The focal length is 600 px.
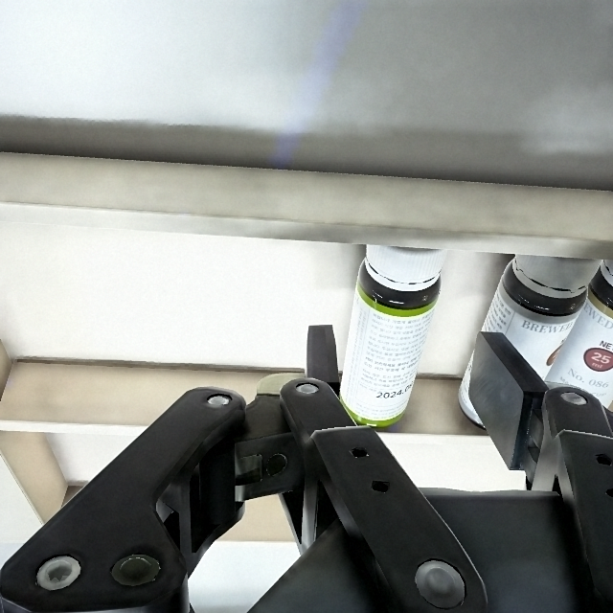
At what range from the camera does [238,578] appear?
364mm

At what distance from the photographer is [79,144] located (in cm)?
15.6

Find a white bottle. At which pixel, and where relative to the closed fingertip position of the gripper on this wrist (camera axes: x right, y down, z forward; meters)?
[398, 332], offset (-0.001, -0.007, -0.005)

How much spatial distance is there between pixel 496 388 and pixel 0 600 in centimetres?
11.7

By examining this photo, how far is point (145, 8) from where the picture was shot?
133 millimetres

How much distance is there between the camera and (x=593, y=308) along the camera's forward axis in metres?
0.173

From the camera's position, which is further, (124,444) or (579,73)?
(124,444)

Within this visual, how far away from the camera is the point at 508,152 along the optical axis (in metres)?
0.159

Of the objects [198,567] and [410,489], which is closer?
[410,489]

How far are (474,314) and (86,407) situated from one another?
0.447ft

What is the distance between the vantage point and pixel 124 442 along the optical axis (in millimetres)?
253

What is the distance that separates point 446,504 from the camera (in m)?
0.096

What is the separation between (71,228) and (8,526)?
0.492 ft

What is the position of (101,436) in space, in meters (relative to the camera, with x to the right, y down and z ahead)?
(-0.086, 0.054, 0.250)

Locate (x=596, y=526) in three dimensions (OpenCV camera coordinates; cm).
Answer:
(4.0, 3.1, 8.3)

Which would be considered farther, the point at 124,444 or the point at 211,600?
the point at 211,600

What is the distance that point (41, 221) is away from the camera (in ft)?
0.462

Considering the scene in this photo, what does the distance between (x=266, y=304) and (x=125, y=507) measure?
0.367 ft
